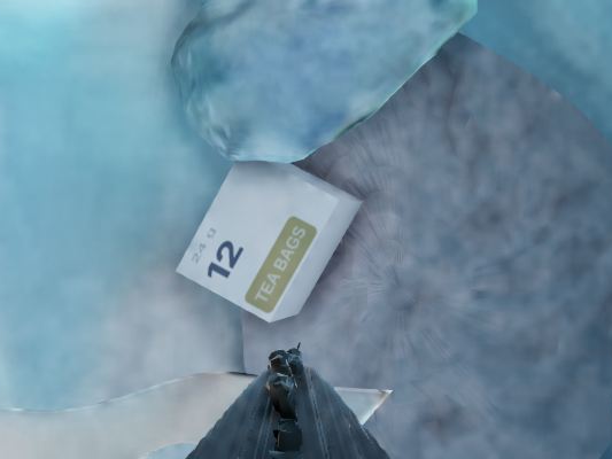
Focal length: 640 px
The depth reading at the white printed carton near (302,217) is 23.6 cm.
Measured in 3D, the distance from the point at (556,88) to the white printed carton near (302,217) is 13.5 cm.
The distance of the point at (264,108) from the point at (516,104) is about 8.9 cm.
